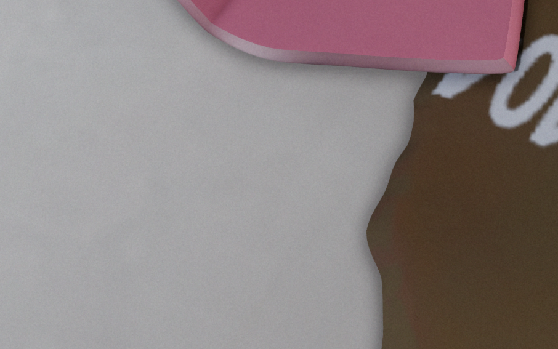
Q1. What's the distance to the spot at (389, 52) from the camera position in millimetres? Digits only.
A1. 326

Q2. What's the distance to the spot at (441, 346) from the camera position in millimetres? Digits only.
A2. 308

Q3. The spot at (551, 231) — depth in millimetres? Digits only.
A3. 314

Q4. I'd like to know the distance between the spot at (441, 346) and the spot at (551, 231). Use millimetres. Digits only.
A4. 47

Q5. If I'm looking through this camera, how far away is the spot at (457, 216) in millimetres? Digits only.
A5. 318

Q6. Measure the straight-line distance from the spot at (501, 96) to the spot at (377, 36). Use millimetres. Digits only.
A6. 42

